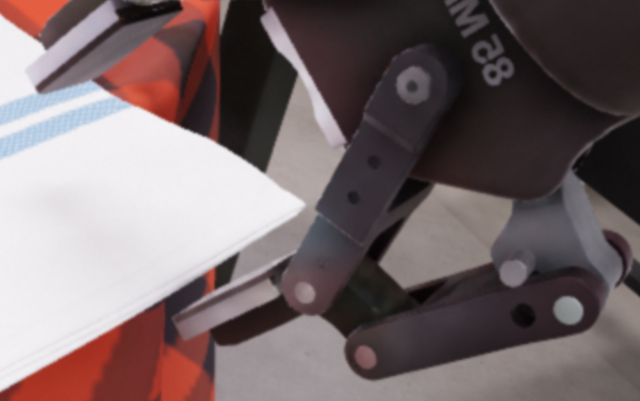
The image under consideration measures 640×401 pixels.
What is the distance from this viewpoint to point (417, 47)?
173 mm

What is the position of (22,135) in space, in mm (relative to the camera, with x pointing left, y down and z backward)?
(83, -18, -274)

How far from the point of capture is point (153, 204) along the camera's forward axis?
264 mm

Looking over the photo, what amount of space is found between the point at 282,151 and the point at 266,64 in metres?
1.22

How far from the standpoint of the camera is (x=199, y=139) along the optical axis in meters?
0.30

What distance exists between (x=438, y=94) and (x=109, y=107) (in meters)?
0.16

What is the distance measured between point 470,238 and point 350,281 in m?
1.73

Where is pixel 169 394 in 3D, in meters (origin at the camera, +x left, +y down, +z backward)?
(0.084, 0.109, -0.542)

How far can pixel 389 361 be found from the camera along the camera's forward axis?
202 mm

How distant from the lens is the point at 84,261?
23.7 centimetres

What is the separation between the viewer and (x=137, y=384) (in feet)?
1.27

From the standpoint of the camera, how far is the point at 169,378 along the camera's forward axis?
53.6 centimetres

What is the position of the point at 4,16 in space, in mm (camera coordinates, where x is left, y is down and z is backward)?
(111, -65, -346)

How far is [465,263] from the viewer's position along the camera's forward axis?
1822 mm

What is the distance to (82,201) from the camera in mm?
256
